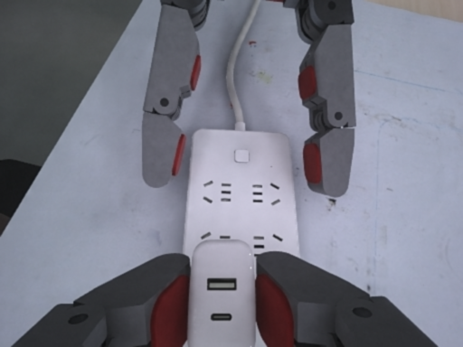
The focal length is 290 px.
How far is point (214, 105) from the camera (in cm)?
30.6
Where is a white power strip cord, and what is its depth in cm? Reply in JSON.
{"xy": [231, 59], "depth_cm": 32.4}
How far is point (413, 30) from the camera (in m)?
0.379
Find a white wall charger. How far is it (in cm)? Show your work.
Position in the image: (210, 296)
Edge pixels: (189, 293), (254, 293)
Apparent size = 254 - 189 = 65 px
Physical size ≈ 2.8 cm
Distance from the camera = focal length × physical size / apparent size = 290 × 2.8 / 65 = 12.5 cm
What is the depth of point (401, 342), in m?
0.081
